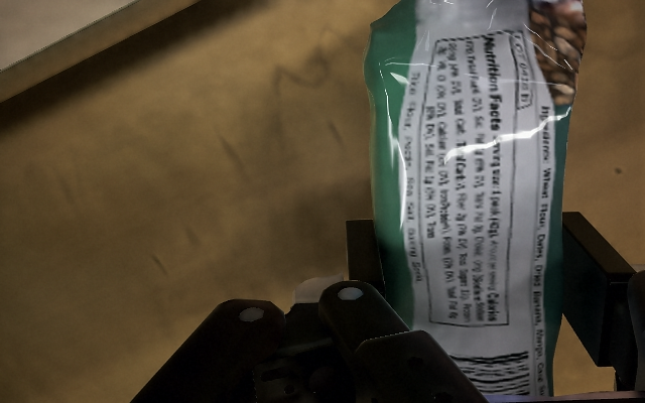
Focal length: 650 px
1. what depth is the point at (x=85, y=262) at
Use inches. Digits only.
9
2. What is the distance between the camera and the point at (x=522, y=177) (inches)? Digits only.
5
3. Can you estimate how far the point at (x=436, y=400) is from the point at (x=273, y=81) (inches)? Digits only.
5
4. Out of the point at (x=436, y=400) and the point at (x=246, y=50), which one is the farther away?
point at (x=246, y=50)
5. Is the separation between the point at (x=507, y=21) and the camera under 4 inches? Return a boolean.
false
